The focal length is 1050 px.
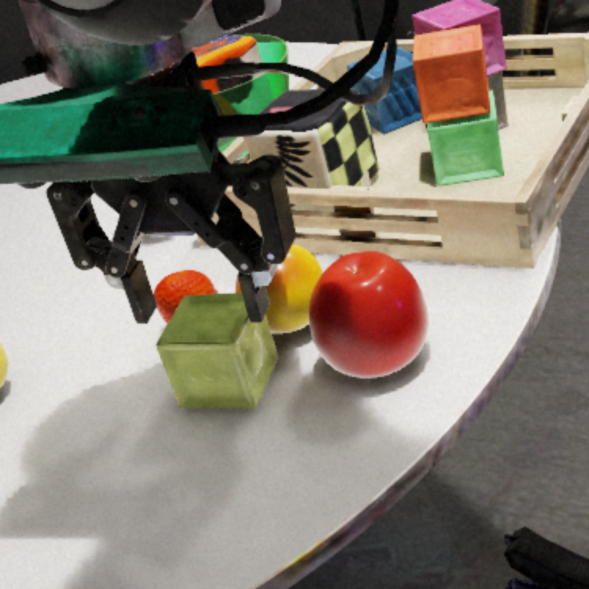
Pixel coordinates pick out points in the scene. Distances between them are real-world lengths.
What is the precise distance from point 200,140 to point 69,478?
0.27 metres

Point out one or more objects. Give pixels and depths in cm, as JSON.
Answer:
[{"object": "light green block", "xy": [203, 360], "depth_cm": 65.7}, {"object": "orange block", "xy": [456, 57], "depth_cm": 79.8}, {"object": "red apple", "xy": [377, 327], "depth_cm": 62.8}]

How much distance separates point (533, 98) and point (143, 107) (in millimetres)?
554

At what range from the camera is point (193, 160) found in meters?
0.49

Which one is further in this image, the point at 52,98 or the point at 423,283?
the point at 423,283

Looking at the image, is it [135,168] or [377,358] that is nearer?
[135,168]

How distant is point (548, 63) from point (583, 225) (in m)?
1.29

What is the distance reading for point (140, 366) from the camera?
0.74 metres

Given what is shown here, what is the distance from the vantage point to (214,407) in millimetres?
674

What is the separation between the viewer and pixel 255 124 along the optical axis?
1.586 feet

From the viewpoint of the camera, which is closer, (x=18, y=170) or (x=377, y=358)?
(x=18, y=170)

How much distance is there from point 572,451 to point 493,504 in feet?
0.53

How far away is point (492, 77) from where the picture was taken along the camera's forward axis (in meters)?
0.89

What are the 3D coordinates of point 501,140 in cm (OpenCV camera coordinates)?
(17.7, -13.1, 89.6)

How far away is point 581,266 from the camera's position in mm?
2056

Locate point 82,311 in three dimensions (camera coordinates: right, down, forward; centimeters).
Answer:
(-16.4, 1.3, 82.1)

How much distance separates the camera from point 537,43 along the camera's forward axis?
0.94 metres

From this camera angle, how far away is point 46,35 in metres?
0.54
